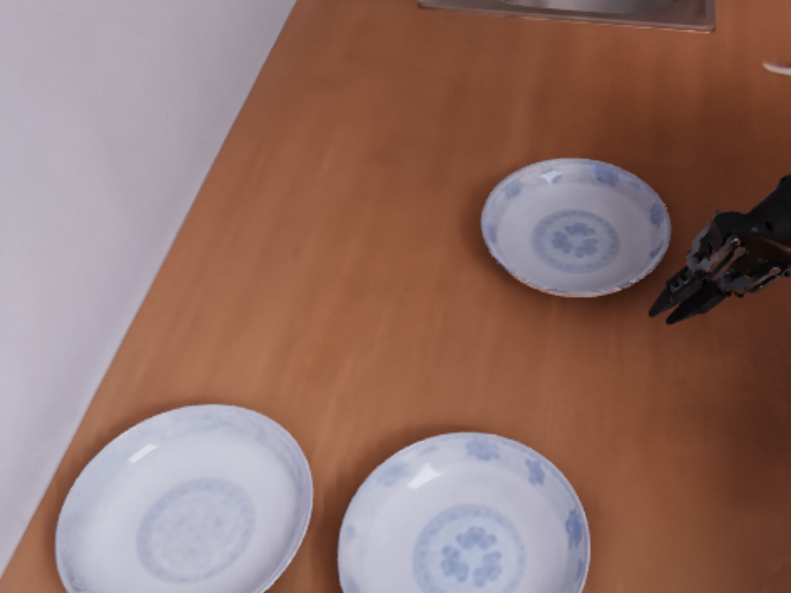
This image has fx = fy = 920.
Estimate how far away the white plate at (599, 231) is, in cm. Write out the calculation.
True span ~ 20.1 cm
Edges: (482, 228), (670, 228)
Span in pixels = 670 - 482 = 188 px
Depth = focal length * true span / span in pixels = 920 * 20.1 / 188 = 98.4 cm
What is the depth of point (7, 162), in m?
0.71
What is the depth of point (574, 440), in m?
0.85
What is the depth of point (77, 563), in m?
0.73
